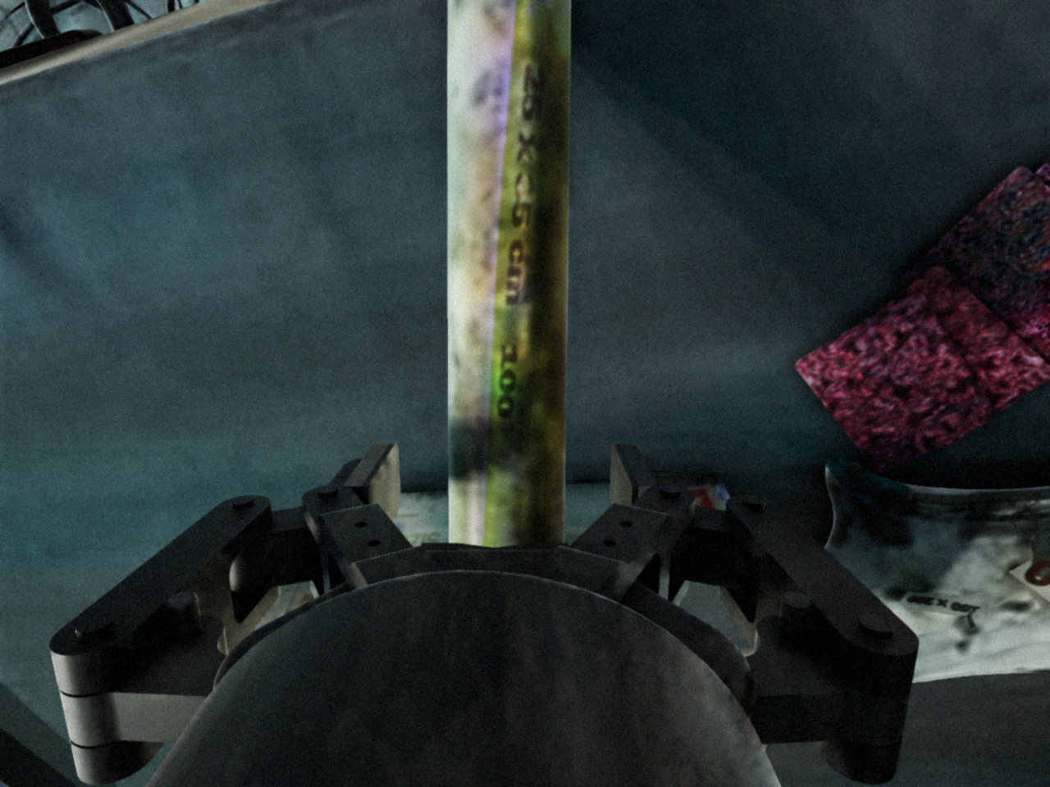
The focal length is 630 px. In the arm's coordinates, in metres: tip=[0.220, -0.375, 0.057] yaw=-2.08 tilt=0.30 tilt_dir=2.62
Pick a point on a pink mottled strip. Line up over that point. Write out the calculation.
Pink mottled strip: at (957, 312)
Spot straight below the gripper: (507, 416)
Error right in the image ≈ 0.187 m
Error up in the image ≈ 0.016 m
Image right, in the arm's axes = (cos(yaw), sin(yaw)) = (cos(-2.08), sin(-2.08)) = (-0.487, -0.873)
Image up, in the arm's axes = (-sin(yaw), cos(yaw)) = (0.873, -0.487)
Move = error right × image right + error up × image up = 0.187 × (-0.487, -0.873) + 0.016 × (0.873, -0.487) = (-0.077, -0.171) m
New position = tip + move = (0.220, -0.375) + (-0.077, -0.171) = (0.143, -0.546) m
Distance to move = √((-0.077)² + (-0.171)²) = 0.188 m
Lined up to begin with (within 0.02 m)? 0.188 ≥ 0.02, so no
